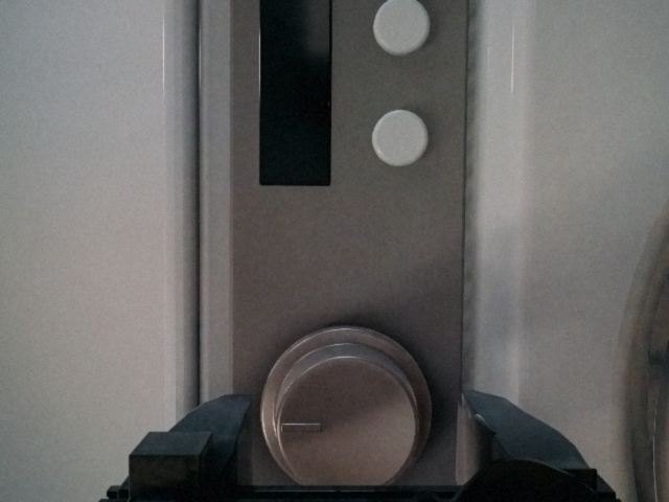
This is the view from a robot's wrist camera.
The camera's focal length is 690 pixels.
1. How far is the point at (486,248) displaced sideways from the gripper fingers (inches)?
right: 1.5
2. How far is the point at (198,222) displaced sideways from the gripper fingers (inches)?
left: 1.8
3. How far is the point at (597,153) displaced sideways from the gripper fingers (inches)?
right: 2.6
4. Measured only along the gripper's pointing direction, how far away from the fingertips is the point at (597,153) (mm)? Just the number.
15
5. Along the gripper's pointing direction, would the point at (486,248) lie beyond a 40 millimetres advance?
no
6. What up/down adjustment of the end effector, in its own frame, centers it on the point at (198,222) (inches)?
up: 2.2
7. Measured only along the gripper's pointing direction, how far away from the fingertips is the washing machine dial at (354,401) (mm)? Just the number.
9
